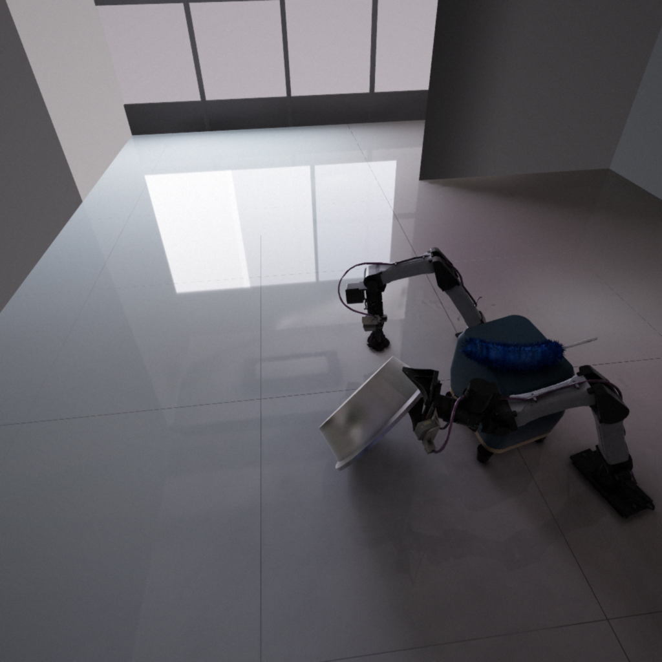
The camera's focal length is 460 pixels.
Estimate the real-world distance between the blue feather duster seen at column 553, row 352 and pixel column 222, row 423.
1.04m.
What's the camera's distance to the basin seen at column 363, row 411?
1.15m.
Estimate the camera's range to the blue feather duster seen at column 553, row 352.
1.24m.
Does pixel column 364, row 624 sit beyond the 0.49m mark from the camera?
Yes.
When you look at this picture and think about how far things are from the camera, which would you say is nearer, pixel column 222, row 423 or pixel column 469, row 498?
Pixel column 469, row 498.
